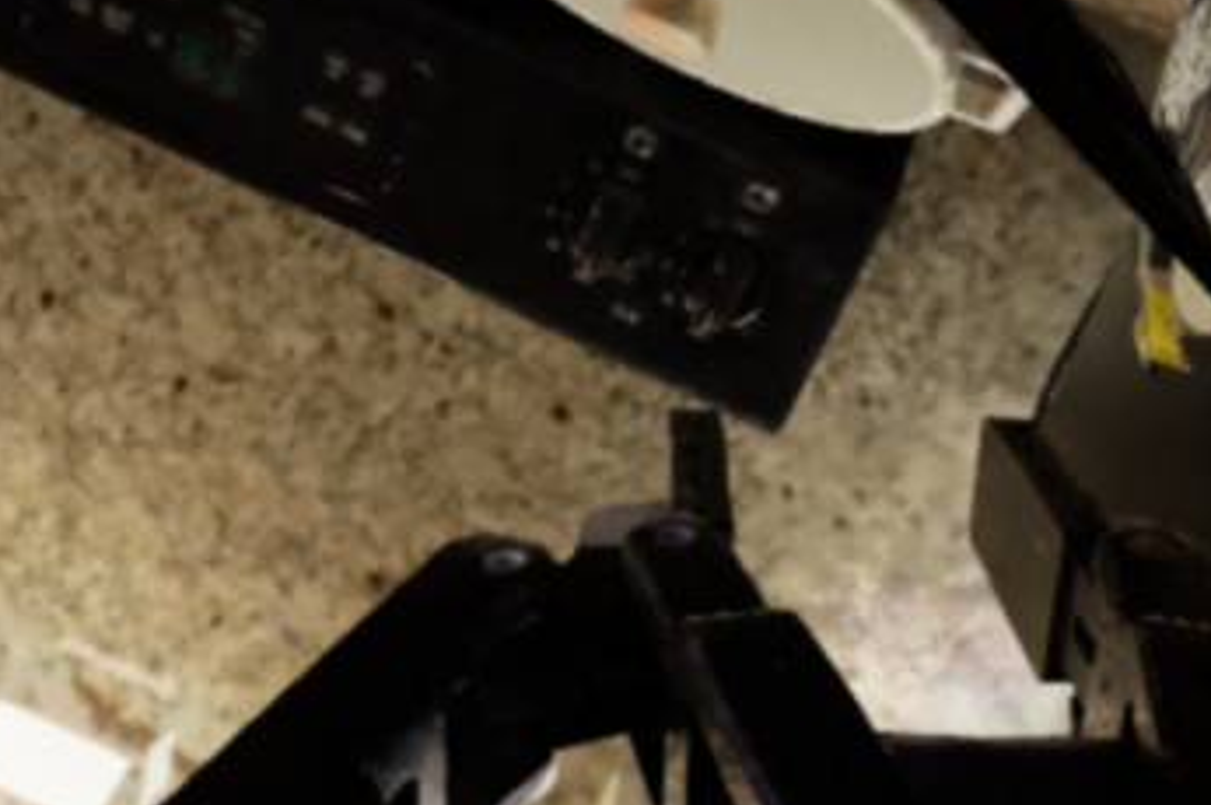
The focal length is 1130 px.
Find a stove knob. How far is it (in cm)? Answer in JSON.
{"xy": [712, 295], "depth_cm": 61.4}
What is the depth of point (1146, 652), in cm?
10.1
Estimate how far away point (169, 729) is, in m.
0.741
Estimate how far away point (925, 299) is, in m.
0.752
